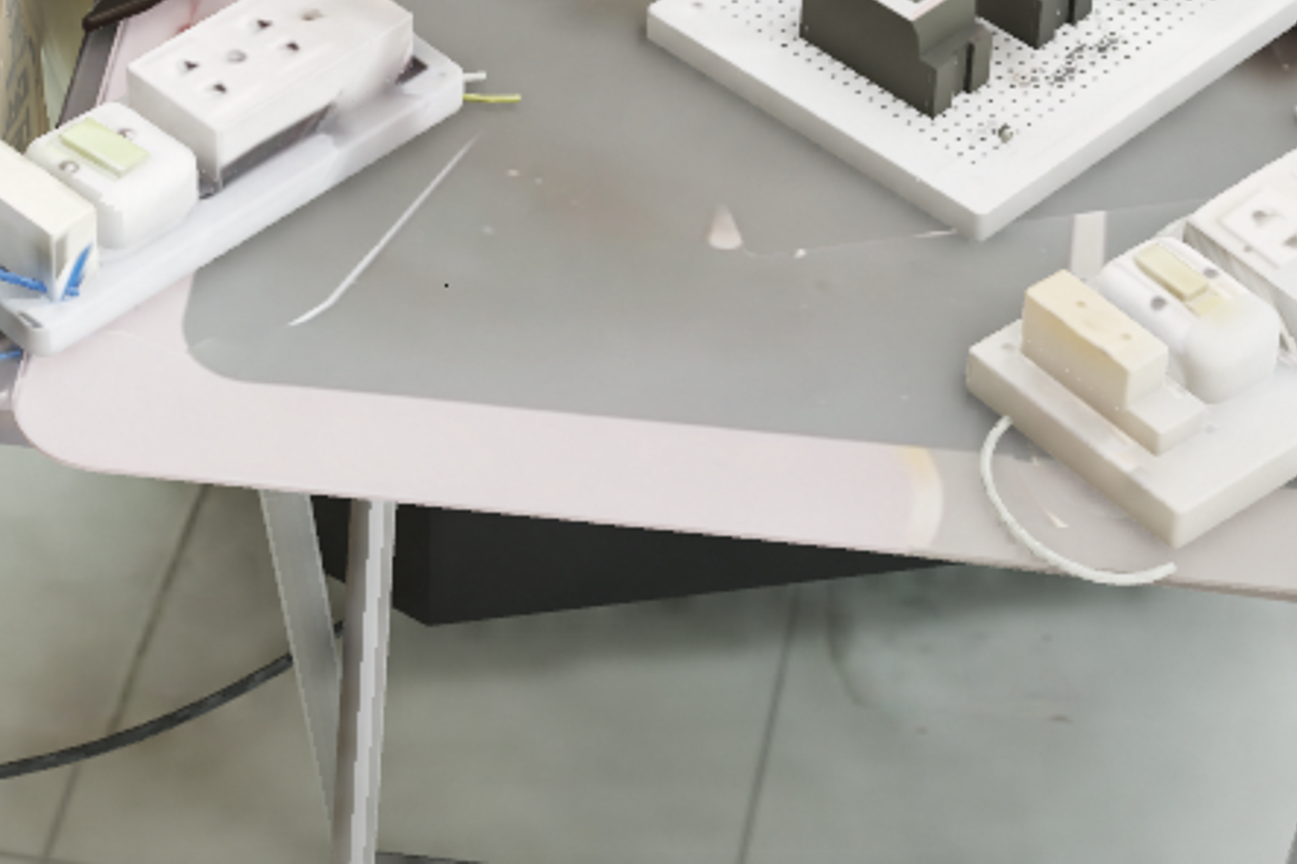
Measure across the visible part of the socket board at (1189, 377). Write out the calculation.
Actual size ≈ 9.6 cm
Endpoints: (1124, 251), (1253, 500)
Size in pixels = sqrt((1253 - 1124)^2 + (500 - 251)^2) = 280 px
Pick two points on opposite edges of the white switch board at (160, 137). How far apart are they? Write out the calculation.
Actual size ≈ 7.4 cm
Endpoints: (125, 70), (222, 251)
Size in pixels = sqrt((222 - 125)^2 + (251 - 70)^2) = 205 px
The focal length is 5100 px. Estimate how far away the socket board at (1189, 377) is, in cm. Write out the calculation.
Distance = focal length * actual size / size in pixels = 5100 * 9.6 / 280 = 174.9 cm
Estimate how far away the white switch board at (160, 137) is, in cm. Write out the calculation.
Distance = focal length * actual size / size in pixels = 5100 * 7.4 / 205 = 184.1 cm
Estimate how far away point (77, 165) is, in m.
1.765
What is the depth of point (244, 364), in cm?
174.2
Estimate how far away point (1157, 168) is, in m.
1.806
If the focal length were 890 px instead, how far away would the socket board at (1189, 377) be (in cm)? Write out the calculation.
Distance = focal length * actual size / size in pixels = 890 * 9.6 / 280 = 30.5 cm
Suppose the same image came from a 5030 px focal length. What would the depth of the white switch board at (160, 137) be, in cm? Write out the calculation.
Distance = focal length * actual size / size in pixels = 5030 * 7.4 / 205 = 181.6 cm
